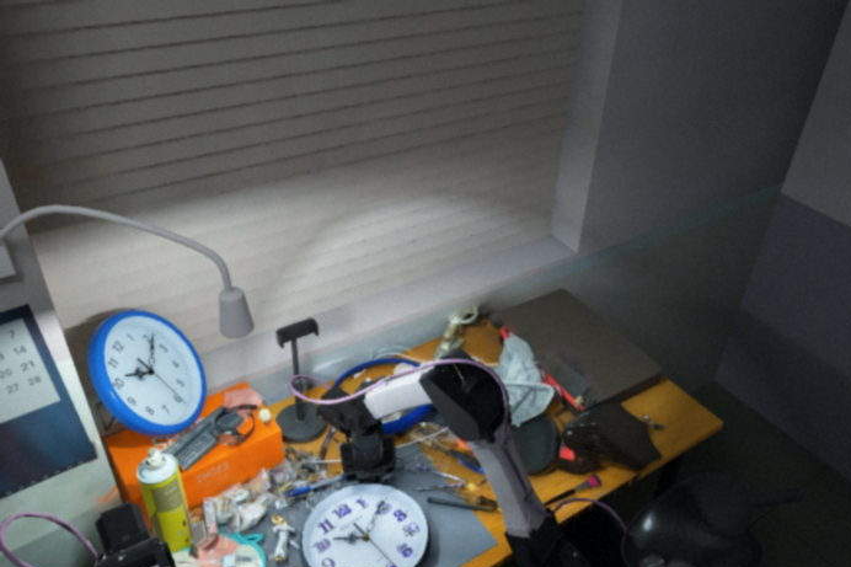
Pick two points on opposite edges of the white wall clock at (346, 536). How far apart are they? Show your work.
True span ≈ 23.7 cm
Endpoints: (300, 536), (430, 536)
Span in pixels = 430 - 300 = 130 px
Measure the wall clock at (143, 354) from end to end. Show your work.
True span ≈ 25.5 cm
Endpoints: (134, 310), (160, 437)
Span in pixels = √((160 - 134)² + (437 - 310)²) = 130 px
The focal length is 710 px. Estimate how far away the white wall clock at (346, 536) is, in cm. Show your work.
Distance = focal length × true span / span in pixels = 710 × 23.7 / 130 = 129.4 cm
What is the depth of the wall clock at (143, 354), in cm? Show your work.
Distance = focal length × true span / span in pixels = 710 × 25.5 / 130 = 139.3 cm
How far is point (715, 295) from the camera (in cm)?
268.6
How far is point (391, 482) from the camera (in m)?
1.464
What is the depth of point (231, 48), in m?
1.286
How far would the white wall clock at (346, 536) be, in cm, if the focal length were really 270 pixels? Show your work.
Distance = focal length × true span / span in pixels = 270 × 23.7 / 130 = 49.2 cm
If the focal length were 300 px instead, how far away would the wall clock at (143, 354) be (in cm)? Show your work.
Distance = focal length × true span / span in pixels = 300 × 25.5 / 130 = 58.8 cm
